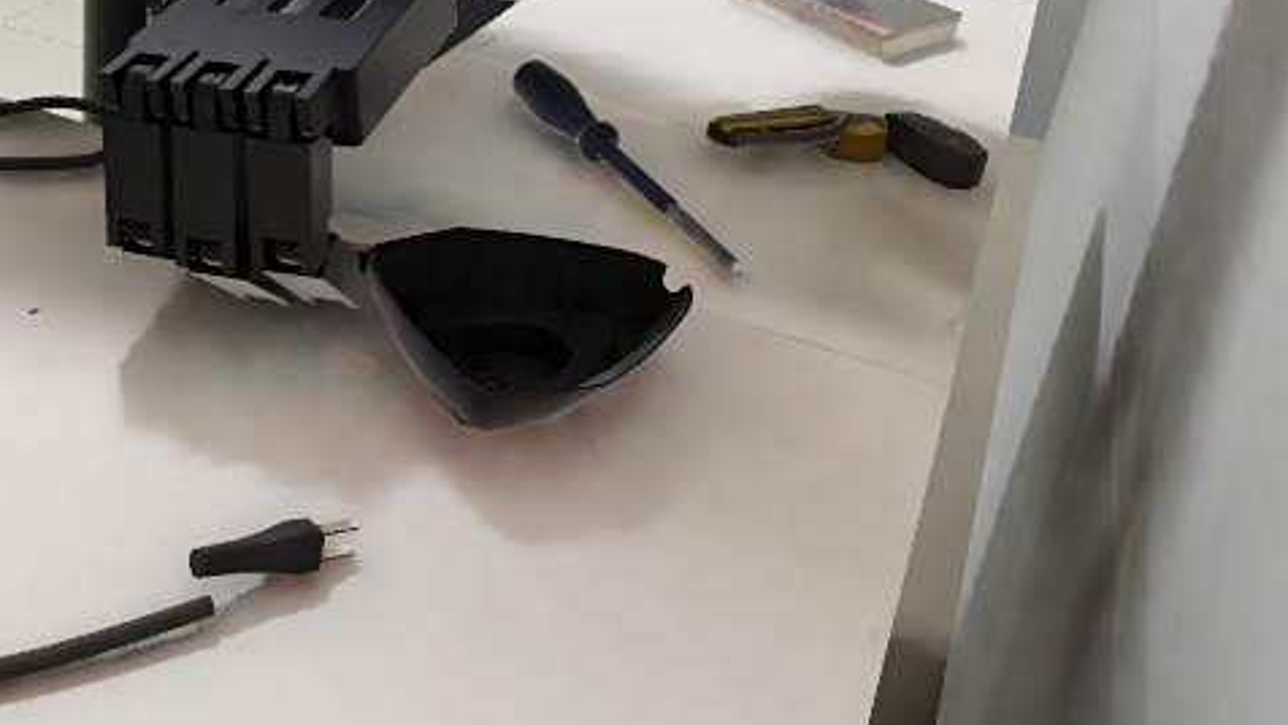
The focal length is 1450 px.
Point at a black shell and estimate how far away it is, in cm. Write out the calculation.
Pixel: (547, 325)
Edge pixels: (389, 328), (675, 328)
Apparent size = 675 - 389 = 286 px
Physical size ~ 13.1 cm
Distance = focal length * physical size / apparent size = 1450 * 13.1 / 286 = 66.4 cm
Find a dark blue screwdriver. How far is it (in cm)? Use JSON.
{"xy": [599, 139], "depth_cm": 85.7}
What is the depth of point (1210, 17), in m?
0.985
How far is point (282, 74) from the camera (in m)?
0.598
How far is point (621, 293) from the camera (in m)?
0.676
